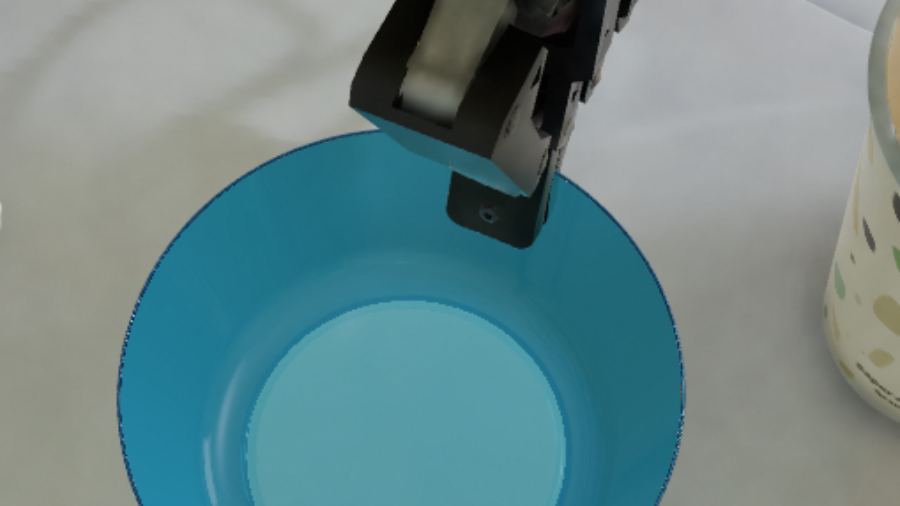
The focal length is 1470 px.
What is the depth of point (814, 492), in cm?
35.4
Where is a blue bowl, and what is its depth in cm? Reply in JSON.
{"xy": [480, 409], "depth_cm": 35.4}
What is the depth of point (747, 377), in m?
0.367
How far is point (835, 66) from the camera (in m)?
0.408
